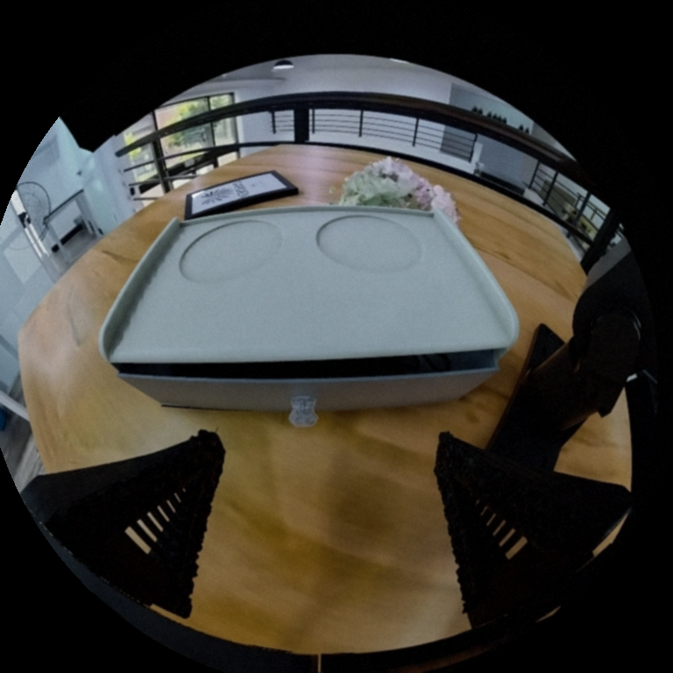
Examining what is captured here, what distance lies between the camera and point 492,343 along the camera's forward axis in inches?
4.53

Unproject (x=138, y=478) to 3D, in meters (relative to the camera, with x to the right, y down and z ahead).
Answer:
(-0.052, 0.037, 0.041)

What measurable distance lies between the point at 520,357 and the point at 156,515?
287 mm

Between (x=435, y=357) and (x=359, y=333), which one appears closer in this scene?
(x=359, y=333)

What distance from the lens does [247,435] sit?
0.498 ft

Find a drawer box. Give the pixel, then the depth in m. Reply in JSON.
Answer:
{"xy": [286, 257], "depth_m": 0.146}

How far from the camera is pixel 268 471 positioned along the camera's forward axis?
0.14m

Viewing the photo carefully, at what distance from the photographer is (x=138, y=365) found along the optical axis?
5.09 inches

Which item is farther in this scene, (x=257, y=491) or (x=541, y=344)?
(x=541, y=344)

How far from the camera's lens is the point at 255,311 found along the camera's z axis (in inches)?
4.68

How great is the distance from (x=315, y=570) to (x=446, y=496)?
0.10 metres

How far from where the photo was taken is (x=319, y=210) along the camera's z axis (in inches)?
7.29

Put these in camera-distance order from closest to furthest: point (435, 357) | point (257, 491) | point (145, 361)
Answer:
1. point (145, 361)
2. point (257, 491)
3. point (435, 357)

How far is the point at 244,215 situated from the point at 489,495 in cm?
23.3

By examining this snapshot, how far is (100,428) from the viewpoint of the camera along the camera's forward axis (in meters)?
0.14

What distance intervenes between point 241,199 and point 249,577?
46.7 centimetres

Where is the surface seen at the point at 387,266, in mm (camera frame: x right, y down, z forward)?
(32, -44, 148)

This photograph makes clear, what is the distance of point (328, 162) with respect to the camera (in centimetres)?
52.5
